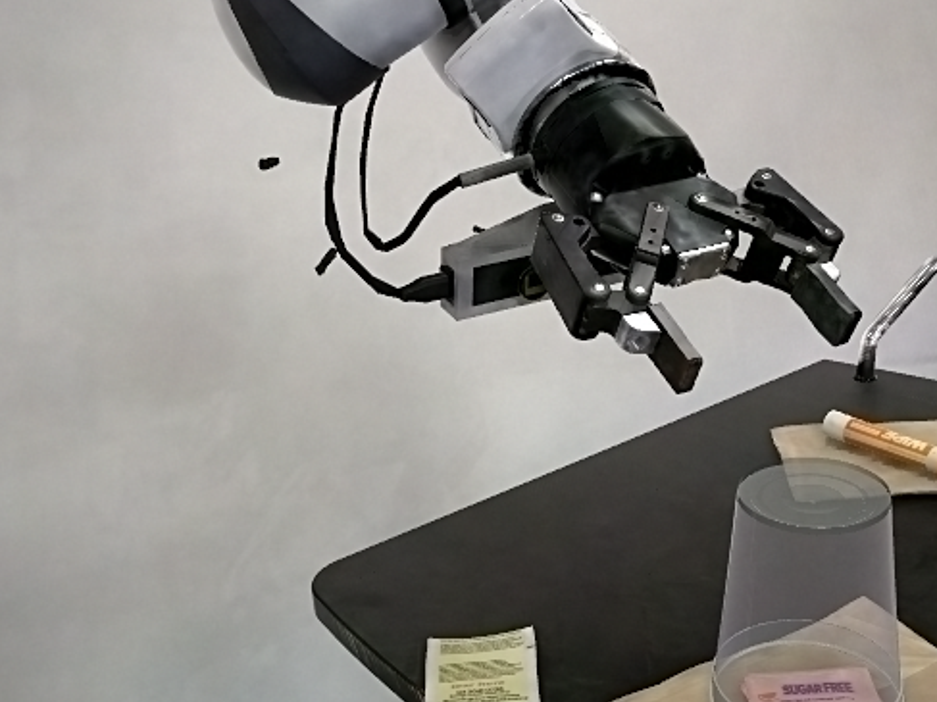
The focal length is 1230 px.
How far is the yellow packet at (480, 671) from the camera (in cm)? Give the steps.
True size ≈ 5.6 cm
Edge pixels: (425, 676), (536, 667)
Size in the image = √((536 - 425)² + (676 - 667)²) = 111 px
Depth = focal length · true size / size in the image = 1230 · 5.6 / 111 = 62.1 cm
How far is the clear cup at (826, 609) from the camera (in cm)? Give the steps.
True size ≈ 7.6 cm
Edge pixels: (723, 609), (896, 609)
Size in the image = 896 - 723 = 173 px
Depth = focal length · true size / size in the image = 1230 · 7.6 / 173 = 54.0 cm
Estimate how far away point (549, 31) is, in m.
0.58
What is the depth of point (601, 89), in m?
0.61
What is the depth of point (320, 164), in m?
1.44
